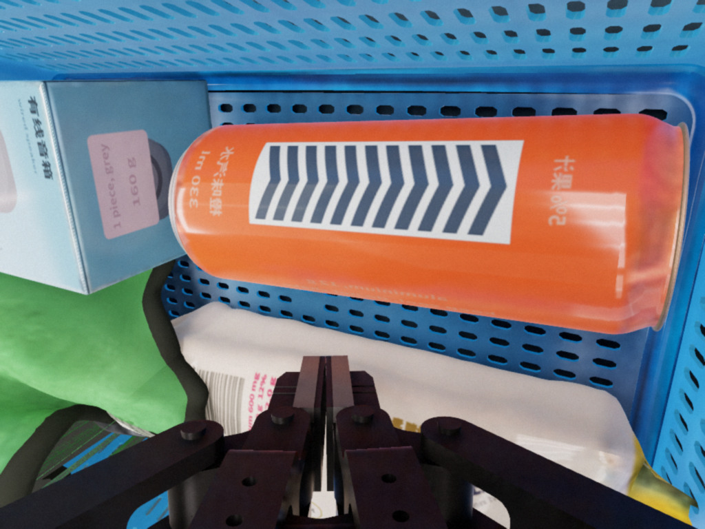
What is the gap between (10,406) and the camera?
20.2 centimetres

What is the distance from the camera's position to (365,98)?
181 mm

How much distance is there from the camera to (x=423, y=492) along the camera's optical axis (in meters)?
0.077

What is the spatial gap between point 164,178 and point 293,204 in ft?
0.264

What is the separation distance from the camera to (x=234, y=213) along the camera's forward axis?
0.499ft

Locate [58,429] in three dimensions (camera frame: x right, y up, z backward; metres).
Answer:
(-0.115, -0.065, -0.195)

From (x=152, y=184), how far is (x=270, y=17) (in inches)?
3.64

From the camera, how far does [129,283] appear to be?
0.234 metres

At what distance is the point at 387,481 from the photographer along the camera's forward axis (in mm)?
82

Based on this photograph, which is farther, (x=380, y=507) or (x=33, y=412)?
(x=33, y=412)

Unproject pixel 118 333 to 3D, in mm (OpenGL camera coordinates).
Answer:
(-99, -29, -211)

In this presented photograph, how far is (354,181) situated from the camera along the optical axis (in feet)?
0.441

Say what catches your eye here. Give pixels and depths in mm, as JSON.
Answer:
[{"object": "orange drink can", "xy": [288, 206], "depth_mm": 143}]

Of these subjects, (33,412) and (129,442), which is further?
(129,442)

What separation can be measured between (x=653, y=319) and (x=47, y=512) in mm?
129

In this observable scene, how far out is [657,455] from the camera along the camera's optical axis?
16.7cm

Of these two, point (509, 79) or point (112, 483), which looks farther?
point (509, 79)

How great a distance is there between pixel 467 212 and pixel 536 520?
6.7cm
